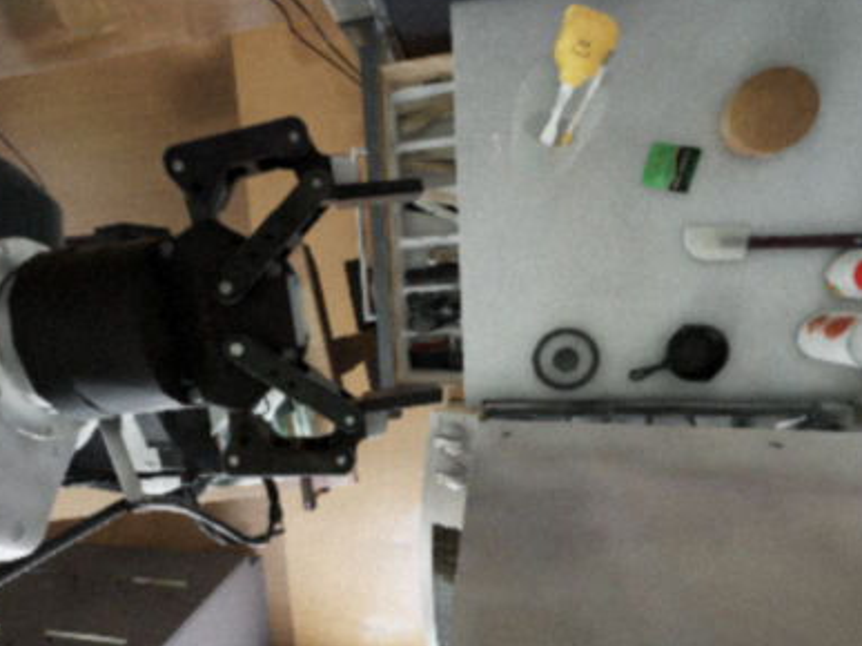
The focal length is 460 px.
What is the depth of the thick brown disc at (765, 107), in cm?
66.4
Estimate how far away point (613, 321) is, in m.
0.785
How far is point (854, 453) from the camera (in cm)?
26.7
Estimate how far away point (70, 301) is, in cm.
16.9
